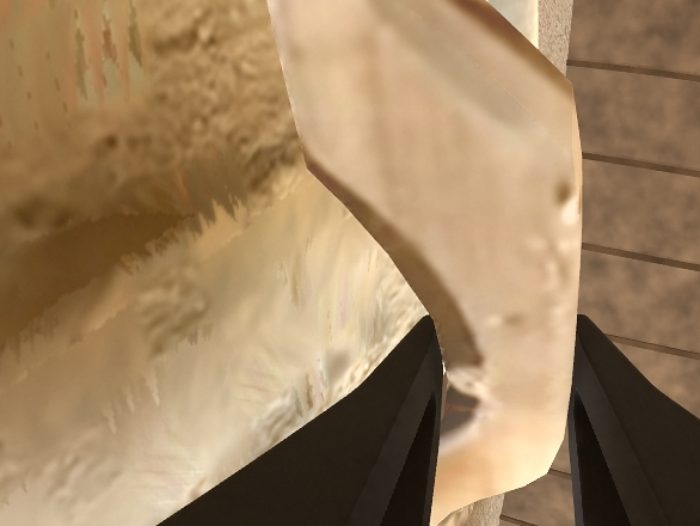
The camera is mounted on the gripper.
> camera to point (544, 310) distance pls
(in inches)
3.3
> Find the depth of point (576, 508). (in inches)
3.6
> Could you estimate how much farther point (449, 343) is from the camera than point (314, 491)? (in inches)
1.6
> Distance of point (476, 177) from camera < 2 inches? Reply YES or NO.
NO
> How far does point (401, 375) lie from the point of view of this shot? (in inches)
3.3
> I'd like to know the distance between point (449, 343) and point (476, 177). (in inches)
1.4
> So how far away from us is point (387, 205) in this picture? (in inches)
3.1
